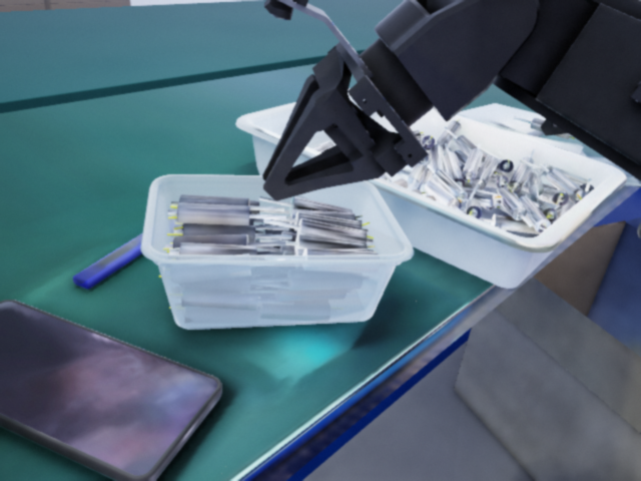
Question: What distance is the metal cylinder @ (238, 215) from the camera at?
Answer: Roughly 40.1 cm.

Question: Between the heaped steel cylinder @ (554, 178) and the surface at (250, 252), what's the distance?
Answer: Best guess: 34.7 cm.

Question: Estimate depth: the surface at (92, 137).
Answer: The depth is 68.3 cm.

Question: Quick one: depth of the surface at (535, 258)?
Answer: 47.3 cm, roughly.

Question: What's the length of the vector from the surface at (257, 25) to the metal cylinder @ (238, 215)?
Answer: I'd say 113.2 cm.

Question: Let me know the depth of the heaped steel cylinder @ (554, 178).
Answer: Approximately 56.9 cm.

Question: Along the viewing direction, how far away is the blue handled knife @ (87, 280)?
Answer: Depth: 42.2 cm.

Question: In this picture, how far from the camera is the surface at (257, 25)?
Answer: About 140.5 cm.

